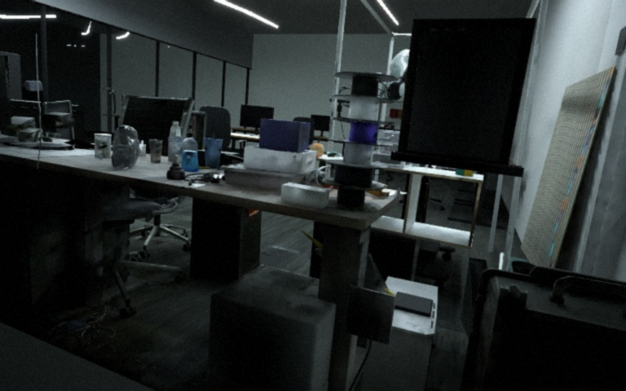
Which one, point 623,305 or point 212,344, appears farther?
point 212,344

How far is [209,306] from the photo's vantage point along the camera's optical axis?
2.089 m

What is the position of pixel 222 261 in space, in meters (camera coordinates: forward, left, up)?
(2.371, 0.552, -0.402)

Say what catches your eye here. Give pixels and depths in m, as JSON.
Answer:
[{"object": "purple box", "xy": [278, 133], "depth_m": 1.414}, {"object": "filament spool", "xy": [363, 133], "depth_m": 1.194}, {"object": "blue cup", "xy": [211, 151], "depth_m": 1.768}, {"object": "whitish cylindrical container", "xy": [101, 142], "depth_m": 1.790}]

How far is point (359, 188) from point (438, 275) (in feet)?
5.434

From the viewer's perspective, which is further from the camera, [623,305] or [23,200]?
[23,200]

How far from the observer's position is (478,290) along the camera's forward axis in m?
1.175

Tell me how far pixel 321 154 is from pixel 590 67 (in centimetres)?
185.1

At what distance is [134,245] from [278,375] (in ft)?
6.670

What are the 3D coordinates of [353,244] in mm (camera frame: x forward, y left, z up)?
(1321, -138, -168)

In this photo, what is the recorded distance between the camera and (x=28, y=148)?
1915mm

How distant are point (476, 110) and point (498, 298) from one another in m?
0.470

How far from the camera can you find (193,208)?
235.5 cm

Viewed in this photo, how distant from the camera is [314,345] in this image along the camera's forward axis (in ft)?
4.024

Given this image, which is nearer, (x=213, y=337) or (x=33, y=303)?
(x=213, y=337)

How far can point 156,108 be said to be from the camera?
225.8cm

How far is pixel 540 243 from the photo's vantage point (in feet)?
8.202

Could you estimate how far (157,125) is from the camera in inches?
88.28
